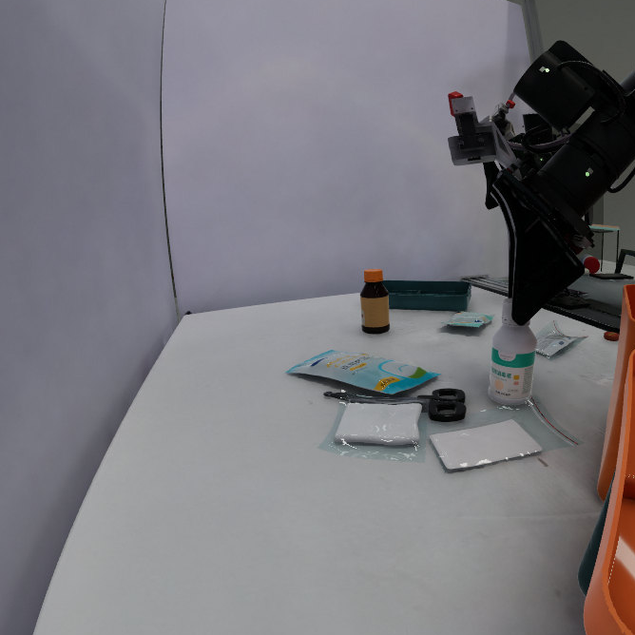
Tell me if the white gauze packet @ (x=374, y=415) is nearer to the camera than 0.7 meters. yep
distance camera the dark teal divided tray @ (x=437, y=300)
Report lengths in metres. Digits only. 0.703
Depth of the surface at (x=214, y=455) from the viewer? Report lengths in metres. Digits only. 0.312
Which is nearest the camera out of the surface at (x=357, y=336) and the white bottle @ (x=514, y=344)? white bottle @ (x=514, y=344)
